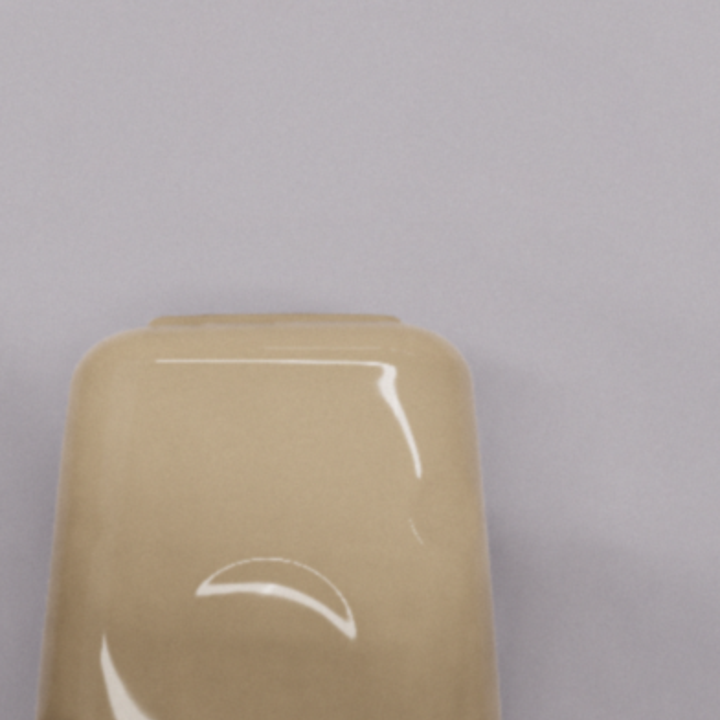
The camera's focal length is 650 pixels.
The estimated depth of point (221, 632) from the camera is 10.3 centimetres.
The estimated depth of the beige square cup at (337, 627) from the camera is 10.3 centimetres.
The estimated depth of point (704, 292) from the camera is 21.6 centimetres.
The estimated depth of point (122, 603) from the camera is 10.4 centimetres.
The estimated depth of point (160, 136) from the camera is 23.6 centimetres.
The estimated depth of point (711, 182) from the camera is 23.0 centimetres.
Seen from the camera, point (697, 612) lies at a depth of 18.3 centimetres.
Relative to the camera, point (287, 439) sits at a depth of 11.2 centimetres.
